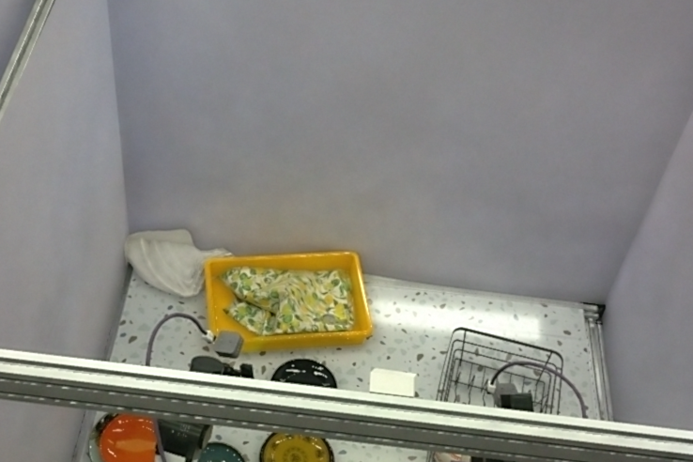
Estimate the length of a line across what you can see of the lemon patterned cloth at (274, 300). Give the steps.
Actual size ≈ 28.9 cm
Opposite edges: (232, 303), (352, 296)
Apparent size = √((352 - 232)² + (303 - 296)²) = 120 px
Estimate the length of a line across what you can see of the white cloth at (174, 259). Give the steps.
Actual size ≈ 15.2 cm
Opposite edges: (160, 289), (188, 232)
Apparent size = √((188 - 160)² + (289 - 232)²) = 64 px
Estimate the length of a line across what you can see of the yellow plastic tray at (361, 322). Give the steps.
Actual size ≈ 37.4 cm
Opposite edges: (207, 306), (367, 297)
Apparent size = √((367 - 207)² + (306 - 297)²) = 160 px
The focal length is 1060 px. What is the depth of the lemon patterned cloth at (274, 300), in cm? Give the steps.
Distance = focal length · actual size / apparent size = 1060 · 28.9 / 120 = 255.3 cm
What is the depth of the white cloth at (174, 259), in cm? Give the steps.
Distance = focal length · actual size / apparent size = 1060 · 15.2 / 64 = 251.8 cm
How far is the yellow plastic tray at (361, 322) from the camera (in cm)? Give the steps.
Distance = focal length · actual size / apparent size = 1060 · 37.4 / 160 = 247.8 cm
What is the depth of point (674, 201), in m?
2.172
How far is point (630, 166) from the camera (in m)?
2.255
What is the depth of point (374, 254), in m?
2.569
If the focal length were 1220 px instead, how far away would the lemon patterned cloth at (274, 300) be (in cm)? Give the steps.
Distance = focal length · actual size / apparent size = 1220 · 28.9 / 120 = 293.8 cm
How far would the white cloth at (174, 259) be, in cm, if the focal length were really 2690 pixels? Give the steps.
Distance = focal length · actual size / apparent size = 2690 · 15.2 / 64 = 638.9 cm
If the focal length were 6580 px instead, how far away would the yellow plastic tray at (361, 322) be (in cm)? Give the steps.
Distance = focal length · actual size / apparent size = 6580 · 37.4 / 160 = 1538.1 cm
